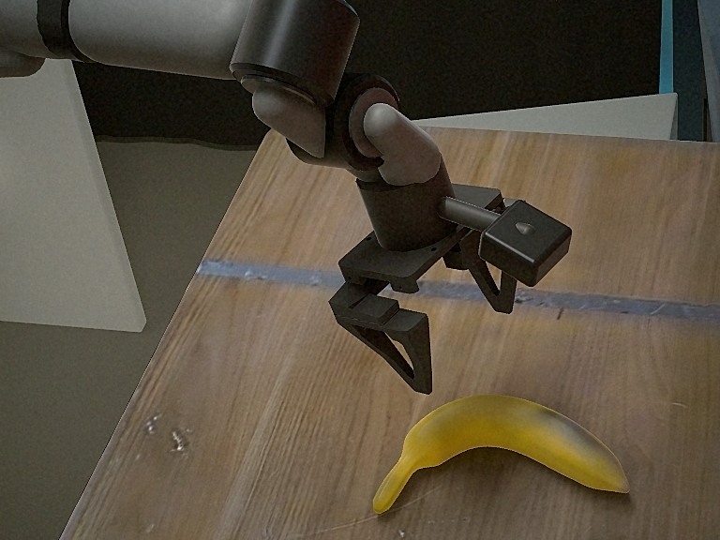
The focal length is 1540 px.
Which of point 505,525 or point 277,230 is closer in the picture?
point 505,525

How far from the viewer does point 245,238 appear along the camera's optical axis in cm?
131.3

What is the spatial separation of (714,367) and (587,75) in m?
1.559

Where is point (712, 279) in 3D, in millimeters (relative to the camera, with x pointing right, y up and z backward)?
(275, -8, -1201)

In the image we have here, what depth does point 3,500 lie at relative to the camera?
7.579 ft

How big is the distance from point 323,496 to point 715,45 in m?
1.469

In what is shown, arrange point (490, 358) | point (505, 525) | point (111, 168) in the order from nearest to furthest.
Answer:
1. point (505, 525)
2. point (490, 358)
3. point (111, 168)

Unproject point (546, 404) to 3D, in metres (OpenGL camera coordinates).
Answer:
(0.136, -0.098, -1.121)

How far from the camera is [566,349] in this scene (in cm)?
116.2

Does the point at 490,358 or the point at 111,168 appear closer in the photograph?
the point at 490,358

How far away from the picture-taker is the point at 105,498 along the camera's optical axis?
1105mm

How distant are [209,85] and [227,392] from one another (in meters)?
1.711

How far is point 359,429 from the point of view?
44.30 inches

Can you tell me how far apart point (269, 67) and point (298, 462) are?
0.351 metres

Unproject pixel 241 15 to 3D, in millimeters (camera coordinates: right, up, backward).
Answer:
(-69, 148, -895)

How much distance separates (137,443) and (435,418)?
0.229m

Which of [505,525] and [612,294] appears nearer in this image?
[505,525]

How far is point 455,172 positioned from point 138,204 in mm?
1566

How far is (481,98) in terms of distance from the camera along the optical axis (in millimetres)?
2718

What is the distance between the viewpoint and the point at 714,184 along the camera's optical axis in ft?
4.232

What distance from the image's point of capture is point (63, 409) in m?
2.444

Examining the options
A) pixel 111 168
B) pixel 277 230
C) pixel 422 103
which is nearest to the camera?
pixel 277 230

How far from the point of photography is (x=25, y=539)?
224.5 cm
